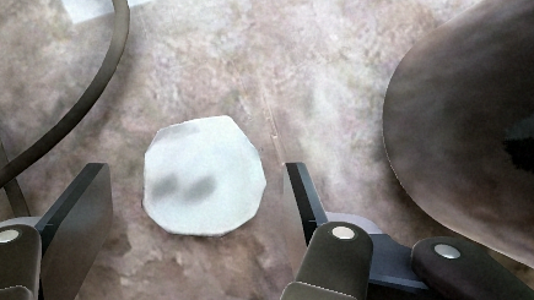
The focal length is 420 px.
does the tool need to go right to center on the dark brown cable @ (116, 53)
no
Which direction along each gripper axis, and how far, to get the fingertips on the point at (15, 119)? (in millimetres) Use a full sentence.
The TCP reaches the point at (15, 119) after a tool-frame translation of 68 millimetres to the left, 16 millimetres up and 22 millimetres forward.
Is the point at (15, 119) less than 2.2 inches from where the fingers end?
no
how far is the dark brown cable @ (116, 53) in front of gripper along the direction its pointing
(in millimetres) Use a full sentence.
The approach depth from the fingertips to the dark brown cable @ (116, 53) is about 15 millimetres.
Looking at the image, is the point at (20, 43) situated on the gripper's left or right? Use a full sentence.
Relative to the gripper, the point at (20, 43) is on the left.
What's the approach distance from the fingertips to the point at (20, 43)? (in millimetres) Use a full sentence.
The approach-axis offset between the TCP and the point at (20, 43) is 31 millimetres.
